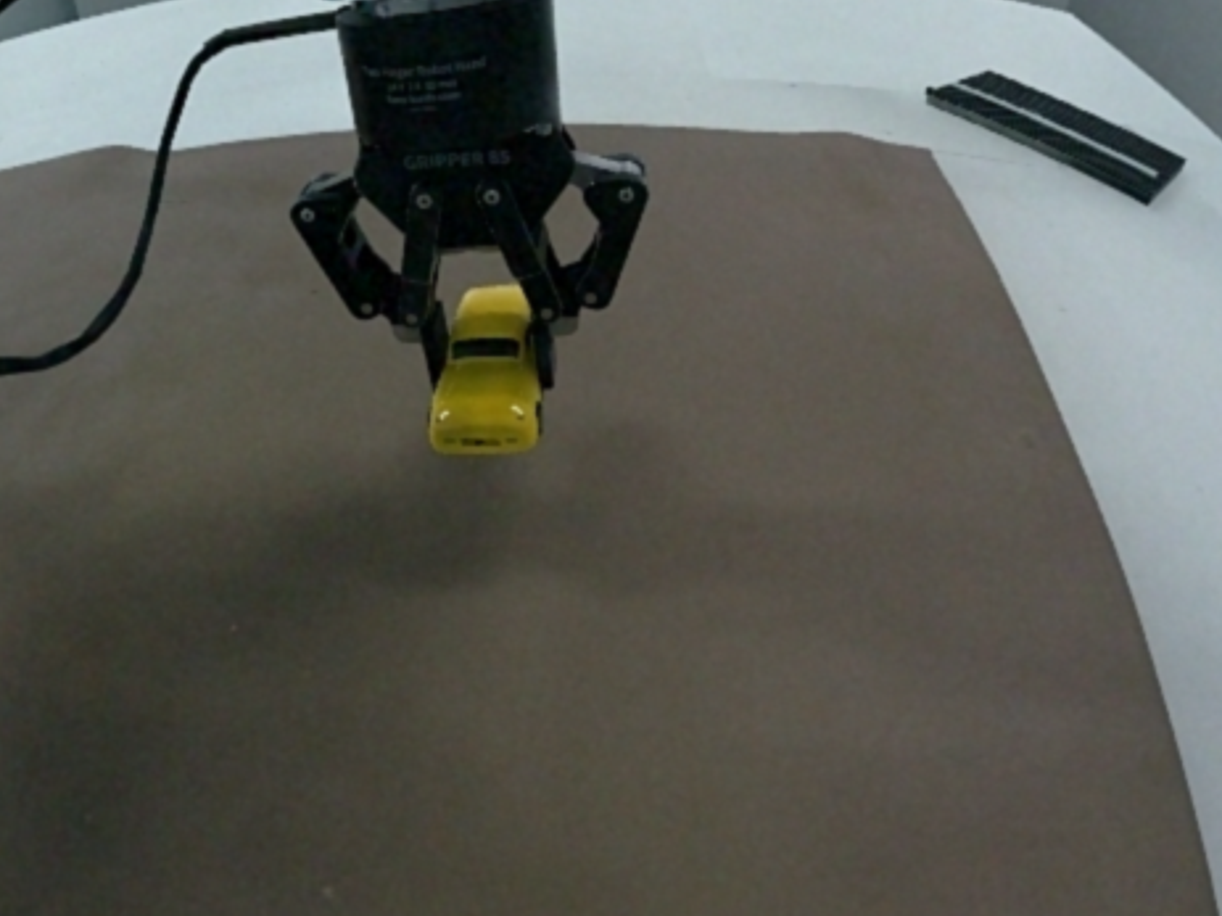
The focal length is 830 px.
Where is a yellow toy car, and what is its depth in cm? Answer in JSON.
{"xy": [497, 381], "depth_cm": 33.4}
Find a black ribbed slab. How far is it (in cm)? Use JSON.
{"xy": [1001, 98], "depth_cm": 78.9}
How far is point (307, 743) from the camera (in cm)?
31.0
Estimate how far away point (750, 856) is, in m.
0.285
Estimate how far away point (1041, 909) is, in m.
0.265
